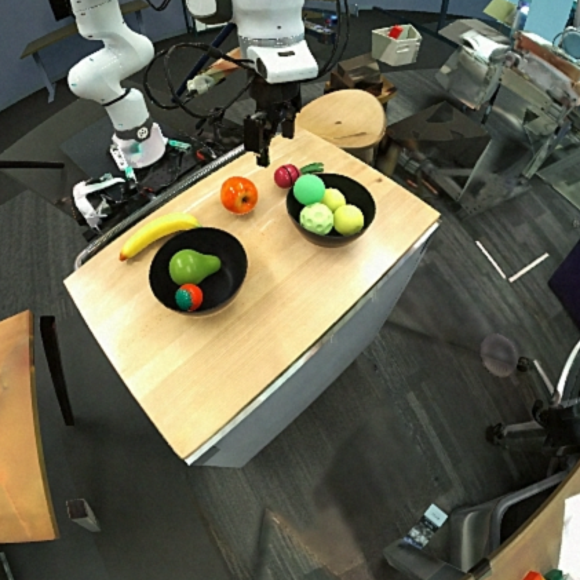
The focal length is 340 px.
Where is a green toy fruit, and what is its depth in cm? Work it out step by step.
Position in the image: (189, 259)
Edges: (169, 263), (209, 274)
Span in pixels = sqrt((209 - 169)^2 + (274 - 263)^2) = 41 px
Real span: about 7.4 cm
Distance = focal length * real span / span in pixels = 340 * 7.4 / 41 = 61.4 cm
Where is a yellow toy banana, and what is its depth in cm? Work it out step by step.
Position in the image: (160, 230)
Edges: (122, 247), (194, 216)
Span in pixels = sqrt((194 - 122)^2 + (247 - 216)^2) = 78 px
Real span: about 15.7 cm
Distance = focal length * real span / span in pixels = 340 * 15.7 / 78 = 68.4 cm
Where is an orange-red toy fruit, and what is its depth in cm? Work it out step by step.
Position in the image: (245, 192)
Edges: (220, 195), (259, 195)
Span in pixels = 259 - 220 = 39 px
Real span: about 7.5 cm
Distance = focal length * real span / span in pixels = 340 * 7.5 / 39 = 65.4 cm
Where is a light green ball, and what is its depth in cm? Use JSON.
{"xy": [303, 188], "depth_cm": 60.5}
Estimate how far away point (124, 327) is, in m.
0.587
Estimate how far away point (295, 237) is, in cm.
66.0
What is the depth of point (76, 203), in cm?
84.6
